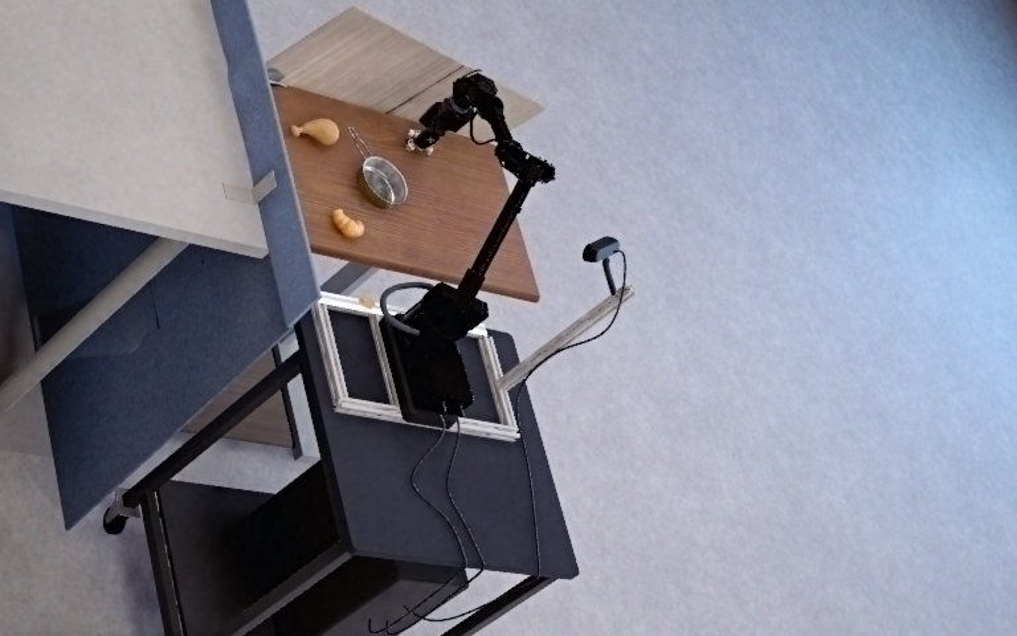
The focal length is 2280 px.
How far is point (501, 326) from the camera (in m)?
5.308
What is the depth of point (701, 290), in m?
5.967
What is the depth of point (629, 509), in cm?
527.6
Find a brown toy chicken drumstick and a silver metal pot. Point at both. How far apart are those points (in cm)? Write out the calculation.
Brown toy chicken drumstick: at (330, 134), depth ≈ 398.8 cm
Silver metal pot: at (389, 184), depth ≈ 408.1 cm
Gap in the image plane ≈ 12.9 cm
Depth gap = 408.1 − 398.8 = 9.3 cm
Straight-line distance = √(gap in the image plane² + depth gap²) = √(12.9² + 9.3²) = 15.9 cm
